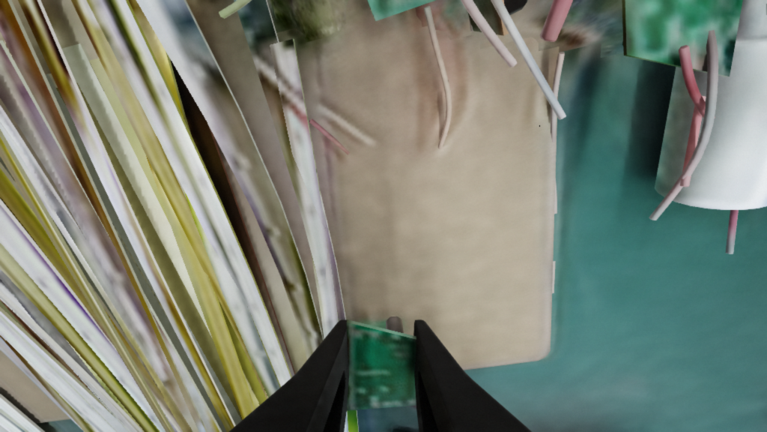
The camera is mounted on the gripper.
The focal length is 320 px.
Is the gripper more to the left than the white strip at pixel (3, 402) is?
No.
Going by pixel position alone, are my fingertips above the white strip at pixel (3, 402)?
Yes.
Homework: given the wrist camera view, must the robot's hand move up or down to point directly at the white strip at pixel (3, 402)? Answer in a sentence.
To line up on the white strip at pixel (3, 402), the camera view shows the gripper should go down.
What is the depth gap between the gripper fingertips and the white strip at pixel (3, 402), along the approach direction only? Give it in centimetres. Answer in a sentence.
Measured along the approach axis, the fingertips are short of the white strip at pixel (3, 402) by 2.7 centimetres.
